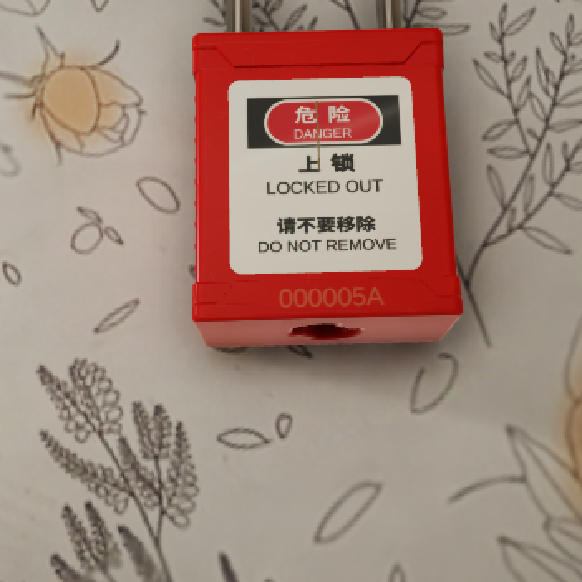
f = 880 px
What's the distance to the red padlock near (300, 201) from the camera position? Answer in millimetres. 127
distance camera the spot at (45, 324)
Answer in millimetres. 143
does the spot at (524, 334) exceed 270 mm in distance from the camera no
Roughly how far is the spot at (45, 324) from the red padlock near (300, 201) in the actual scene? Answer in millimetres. 48
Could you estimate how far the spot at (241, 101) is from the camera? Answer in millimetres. 131
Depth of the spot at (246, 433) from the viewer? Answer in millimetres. 139
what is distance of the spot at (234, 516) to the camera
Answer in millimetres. 136
